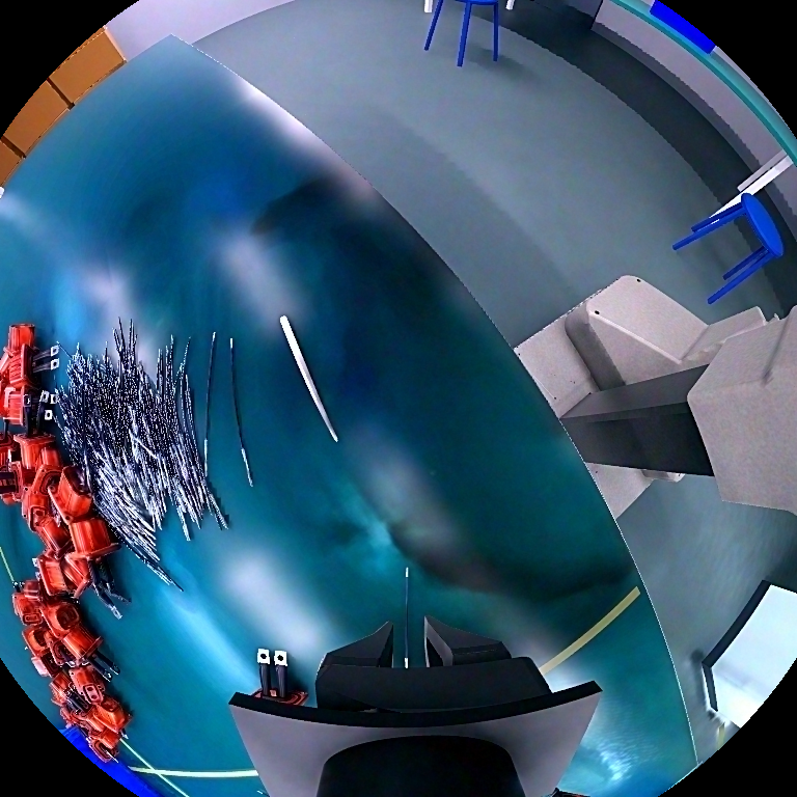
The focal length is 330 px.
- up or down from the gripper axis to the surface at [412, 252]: up
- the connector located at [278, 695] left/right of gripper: left
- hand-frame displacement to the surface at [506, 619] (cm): right: 6.6, down: 1.7 and forward: 2.7
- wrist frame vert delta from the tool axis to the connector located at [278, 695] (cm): down: 7.8
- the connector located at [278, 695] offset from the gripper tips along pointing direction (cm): 0.9
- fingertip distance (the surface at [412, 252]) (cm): 22.6
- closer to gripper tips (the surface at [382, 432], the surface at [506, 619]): surface at [506, 619]
